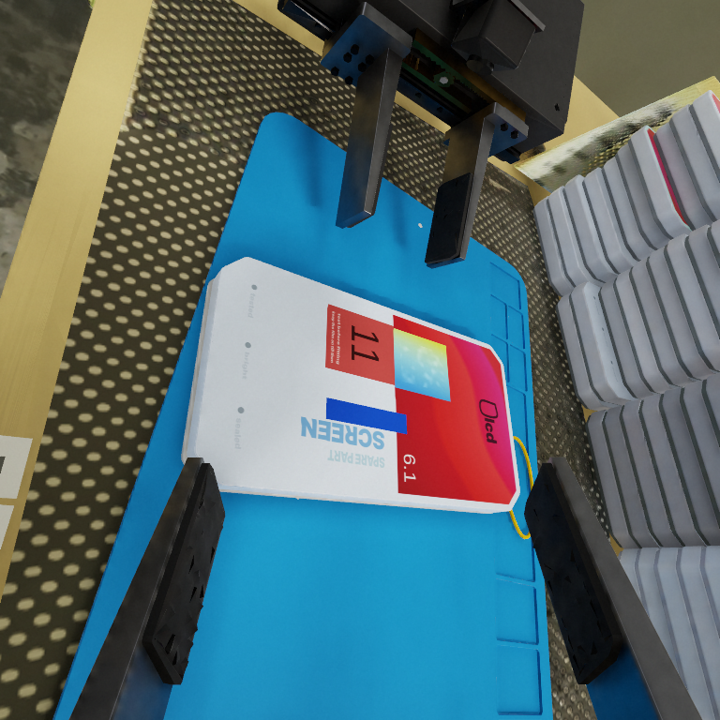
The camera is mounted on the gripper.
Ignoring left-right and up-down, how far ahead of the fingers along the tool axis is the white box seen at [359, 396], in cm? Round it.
7 centimeters
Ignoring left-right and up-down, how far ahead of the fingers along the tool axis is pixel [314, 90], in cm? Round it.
24 centimeters
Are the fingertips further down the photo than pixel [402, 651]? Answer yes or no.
no
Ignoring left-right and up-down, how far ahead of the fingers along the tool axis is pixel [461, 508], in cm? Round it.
5 centimeters
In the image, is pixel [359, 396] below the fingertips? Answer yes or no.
no
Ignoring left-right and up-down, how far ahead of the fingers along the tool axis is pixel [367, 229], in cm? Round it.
17 centimeters
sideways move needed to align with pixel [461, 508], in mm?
right: 43 millimeters
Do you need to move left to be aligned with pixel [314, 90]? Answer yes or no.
yes
